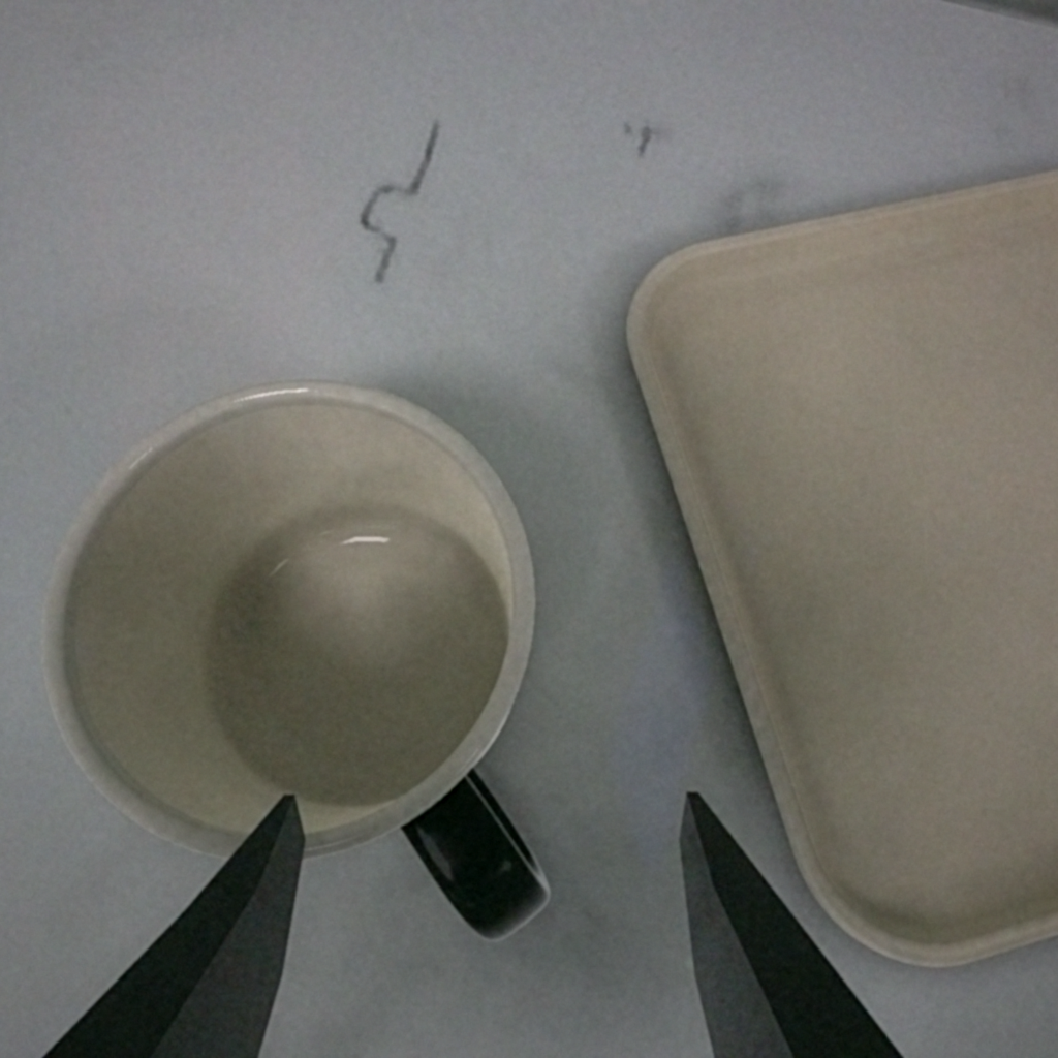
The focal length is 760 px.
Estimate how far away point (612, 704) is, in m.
0.225
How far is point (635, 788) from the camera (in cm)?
21.8
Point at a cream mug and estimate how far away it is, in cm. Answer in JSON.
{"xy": [214, 558], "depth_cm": 20.2}
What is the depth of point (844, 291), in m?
0.263
